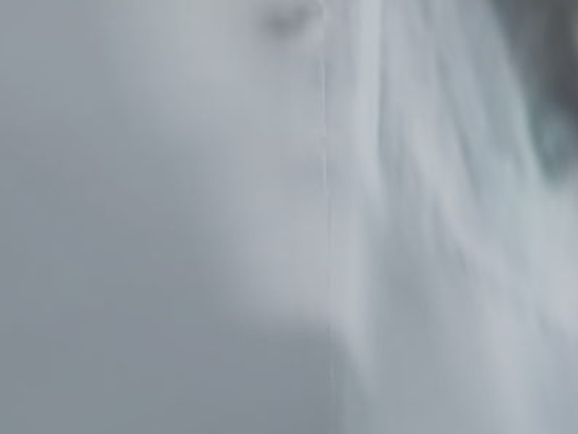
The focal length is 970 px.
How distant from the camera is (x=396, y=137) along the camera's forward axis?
376 millimetres

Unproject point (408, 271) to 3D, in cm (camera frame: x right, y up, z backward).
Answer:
(4.9, -2.3, -40.7)

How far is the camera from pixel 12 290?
20.64 inches

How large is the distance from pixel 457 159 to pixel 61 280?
0.288 m

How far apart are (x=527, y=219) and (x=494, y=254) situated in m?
0.035

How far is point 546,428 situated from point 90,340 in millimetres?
353

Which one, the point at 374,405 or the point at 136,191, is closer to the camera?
the point at 136,191

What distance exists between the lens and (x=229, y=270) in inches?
21.99

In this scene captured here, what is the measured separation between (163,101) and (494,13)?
0.736ft

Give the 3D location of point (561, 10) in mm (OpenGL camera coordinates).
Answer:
(59, 45, -211)

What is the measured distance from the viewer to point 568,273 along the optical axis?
240 millimetres

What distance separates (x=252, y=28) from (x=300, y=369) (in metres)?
0.307

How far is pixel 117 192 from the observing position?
48.5cm

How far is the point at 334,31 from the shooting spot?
41.8cm

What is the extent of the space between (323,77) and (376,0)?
89 mm

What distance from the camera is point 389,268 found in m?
0.442

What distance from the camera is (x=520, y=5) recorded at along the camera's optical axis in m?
0.231

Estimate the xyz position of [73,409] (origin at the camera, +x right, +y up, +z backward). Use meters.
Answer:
(-0.140, -0.125, -0.635)

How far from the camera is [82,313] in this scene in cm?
55.6
